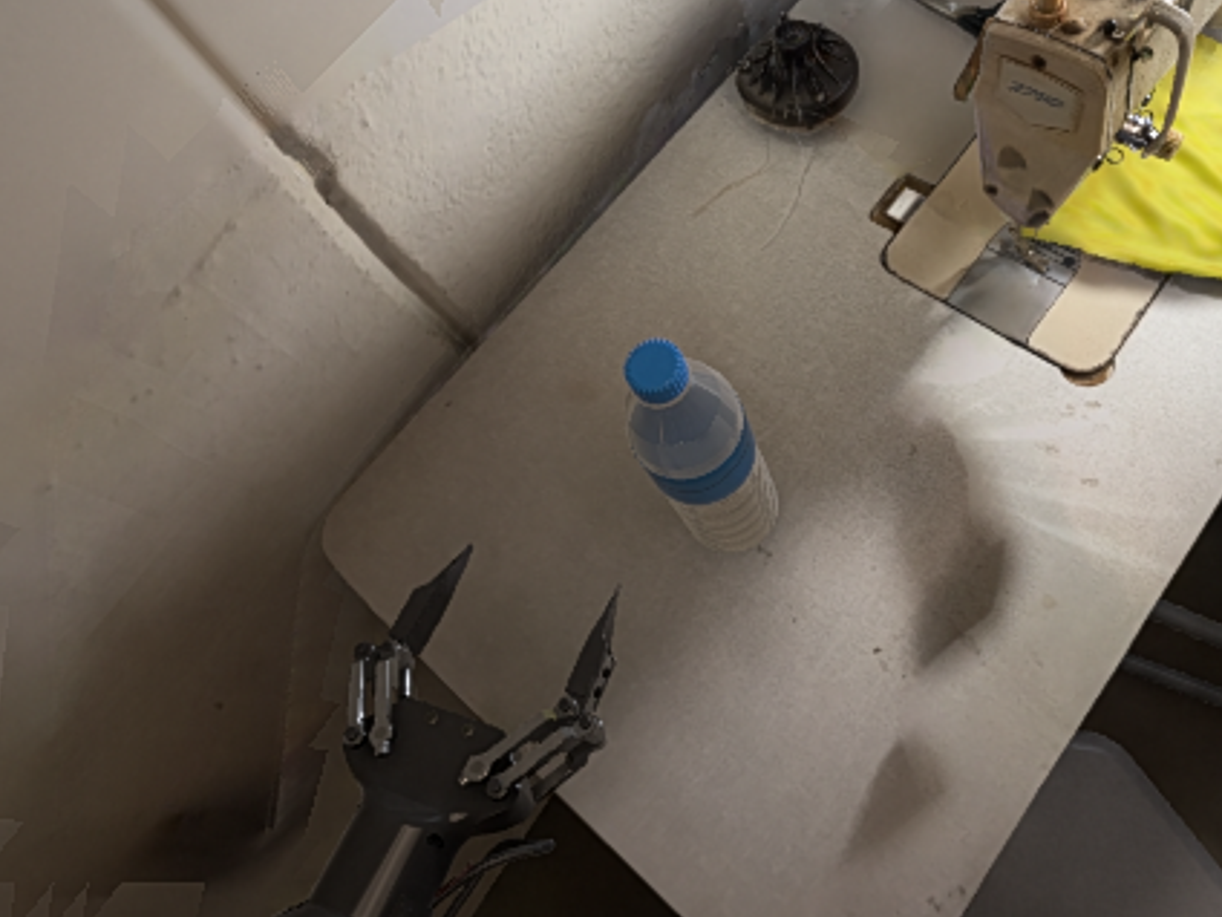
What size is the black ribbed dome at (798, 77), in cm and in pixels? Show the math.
Real size ≈ 10.2 cm
Edge pixels: (761, 121), (836, 35)
Apparent size = √((836 − 761)² + (121 − 35)²) = 114 px
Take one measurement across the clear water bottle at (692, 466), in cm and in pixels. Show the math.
Real size ≈ 5.9 cm
Edge pixels: (657, 485), (751, 435)
Apparent size = √((751 − 657)² + (485 − 435)²) = 106 px
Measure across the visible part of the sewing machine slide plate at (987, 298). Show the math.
Real size ≈ 6.2 cm
Edge pixels: (967, 274), (1042, 317)
Apparent size = √((1042 − 967)² + (317 − 274)²) = 86 px
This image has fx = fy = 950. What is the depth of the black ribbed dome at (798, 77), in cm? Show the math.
Distance = focal length × real size ÷ apparent size = 950 × 10.2 ÷ 114 = 85.0 cm
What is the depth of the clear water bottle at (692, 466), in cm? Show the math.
Distance = focal length × real size ÷ apparent size = 950 × 5.9 ÷ 106 = 52.9 cm
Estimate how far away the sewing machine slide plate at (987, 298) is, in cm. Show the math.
Distance = focal length × real size ÷ apparent size = 950 × 6.2 ÷ 86 = 68.5 cm
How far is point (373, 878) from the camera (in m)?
0.391
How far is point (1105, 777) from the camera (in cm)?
98.7
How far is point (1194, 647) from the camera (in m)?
1.270
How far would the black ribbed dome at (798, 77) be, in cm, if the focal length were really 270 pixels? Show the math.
Distance = focal length × real size ÷ apparent size = 270 × 10.2 ÷ 114 = 24.2 cm
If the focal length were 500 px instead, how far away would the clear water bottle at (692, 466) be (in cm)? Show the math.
Distance = focal length × real size ÷ apparent size = 500 × 5.9 ÷ 106 = 27.8 cm
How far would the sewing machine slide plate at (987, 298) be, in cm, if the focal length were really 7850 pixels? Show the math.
Distance = focal length × real size ÷ apparent size = 7850 × 6.2 ÷ 86 = 565.9 cm
